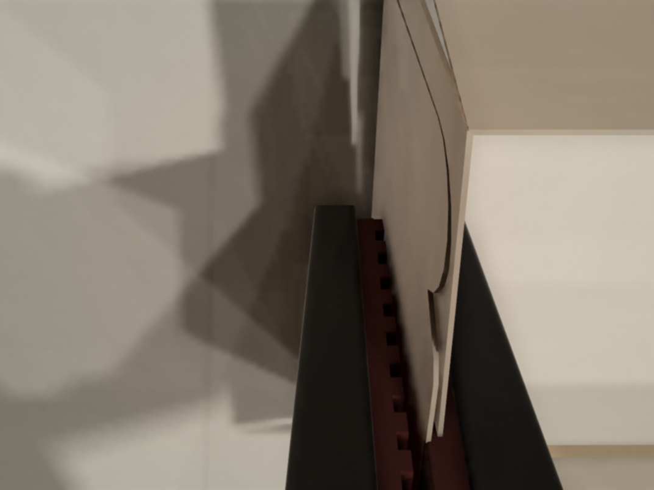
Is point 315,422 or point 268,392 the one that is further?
point 268,392

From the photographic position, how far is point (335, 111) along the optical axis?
109 millimetres

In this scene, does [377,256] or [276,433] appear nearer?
[377,256]

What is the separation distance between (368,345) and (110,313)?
62mm

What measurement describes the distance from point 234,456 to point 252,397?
0.015 m

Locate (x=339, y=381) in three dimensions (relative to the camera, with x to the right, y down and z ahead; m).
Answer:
(0.001, 0.012, 0.075)

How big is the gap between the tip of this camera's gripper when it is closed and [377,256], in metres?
0.012

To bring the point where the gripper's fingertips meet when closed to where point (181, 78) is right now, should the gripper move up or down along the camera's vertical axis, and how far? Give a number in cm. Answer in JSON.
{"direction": "up", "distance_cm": 2.7}

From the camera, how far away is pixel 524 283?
116mm

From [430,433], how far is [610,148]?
0.163 feet

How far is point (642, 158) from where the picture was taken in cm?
10.4

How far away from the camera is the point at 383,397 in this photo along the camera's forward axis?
2.94 inches

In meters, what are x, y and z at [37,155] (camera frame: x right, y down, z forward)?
(-0.039, -0.012, 0.112)

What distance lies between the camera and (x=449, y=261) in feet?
0.201

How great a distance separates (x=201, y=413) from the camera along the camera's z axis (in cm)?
14.3

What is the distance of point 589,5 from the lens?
66 mm

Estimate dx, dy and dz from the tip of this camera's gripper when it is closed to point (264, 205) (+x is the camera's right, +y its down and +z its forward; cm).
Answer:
(-1.6, -1.2, 1.6)

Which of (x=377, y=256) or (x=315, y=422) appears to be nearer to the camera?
(x=315, y=422)

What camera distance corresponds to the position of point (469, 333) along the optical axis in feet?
0.263

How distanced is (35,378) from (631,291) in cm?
9.3

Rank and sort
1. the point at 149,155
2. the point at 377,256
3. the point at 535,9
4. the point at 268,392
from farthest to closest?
the point at 268,392 > the point at 149,155 > the point at 377,256 > the point at 535,9

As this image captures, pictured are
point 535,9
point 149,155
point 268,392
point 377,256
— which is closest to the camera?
point 535,9

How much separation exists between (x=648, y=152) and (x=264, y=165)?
0.049 metres

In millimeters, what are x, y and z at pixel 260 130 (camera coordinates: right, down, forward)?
(-9, -15, 111)

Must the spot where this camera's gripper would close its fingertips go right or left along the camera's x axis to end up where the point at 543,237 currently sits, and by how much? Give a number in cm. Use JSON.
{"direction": "right", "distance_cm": 2.1}

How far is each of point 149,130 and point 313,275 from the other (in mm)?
37

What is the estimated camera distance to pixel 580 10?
0.214 ft
